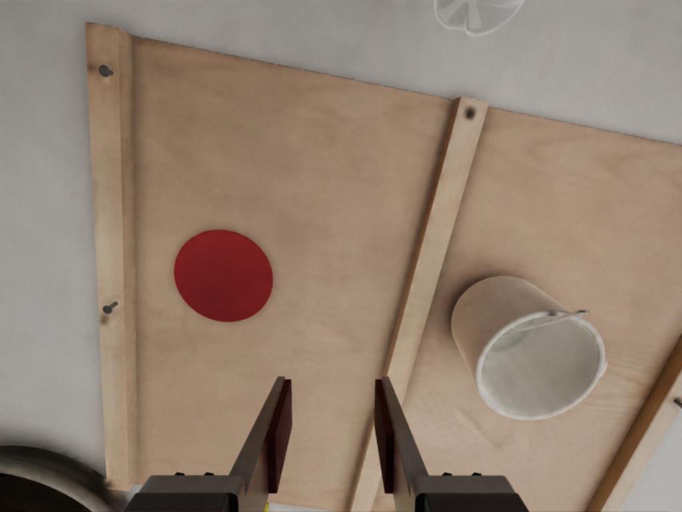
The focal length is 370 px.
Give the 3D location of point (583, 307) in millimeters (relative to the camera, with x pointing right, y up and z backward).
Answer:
(225, -47, -339)

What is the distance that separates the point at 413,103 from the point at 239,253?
18.9 centimetres

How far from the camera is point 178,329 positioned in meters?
0.347

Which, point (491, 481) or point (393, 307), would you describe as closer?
point (491, 481)

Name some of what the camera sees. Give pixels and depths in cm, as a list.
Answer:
- spoon (565, 317): 22.4 cm
- red round coaster (222, 271): 32.6 cm

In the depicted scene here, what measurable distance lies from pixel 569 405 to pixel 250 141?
313mm

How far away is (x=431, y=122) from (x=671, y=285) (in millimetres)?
267

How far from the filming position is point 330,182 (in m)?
0.304

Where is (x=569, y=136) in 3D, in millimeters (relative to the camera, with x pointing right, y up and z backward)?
(183, 96, -292)

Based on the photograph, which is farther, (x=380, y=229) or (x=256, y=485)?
(x=380, y=229)

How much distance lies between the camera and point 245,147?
295 mm

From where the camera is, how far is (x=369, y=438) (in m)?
0.368

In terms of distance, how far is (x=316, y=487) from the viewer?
408 millimetres

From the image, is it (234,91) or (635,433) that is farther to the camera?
(635,433)

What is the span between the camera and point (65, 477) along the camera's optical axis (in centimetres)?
37.0

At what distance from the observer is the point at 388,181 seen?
30.4cm

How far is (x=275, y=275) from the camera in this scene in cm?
33.0
